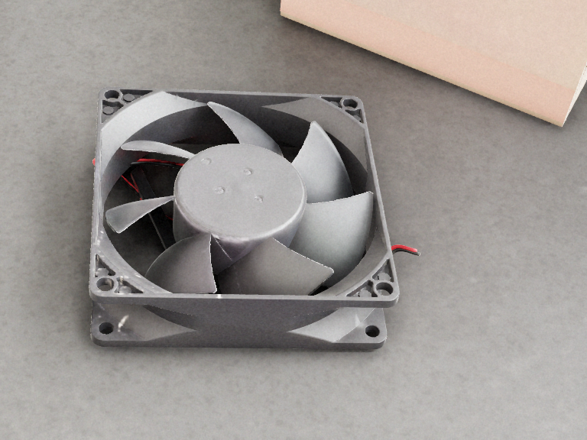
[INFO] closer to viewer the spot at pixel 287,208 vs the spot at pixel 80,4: The spot at pixel 287,208.
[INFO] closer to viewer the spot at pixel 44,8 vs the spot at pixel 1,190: The spot at pixel 1,190.
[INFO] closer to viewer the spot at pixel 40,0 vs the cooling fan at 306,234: The cooling fan at 306,234.
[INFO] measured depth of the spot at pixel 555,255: 14.7 inches.
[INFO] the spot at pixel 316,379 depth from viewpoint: 13.0 inches.
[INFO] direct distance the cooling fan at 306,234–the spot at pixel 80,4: 6.4 inches.
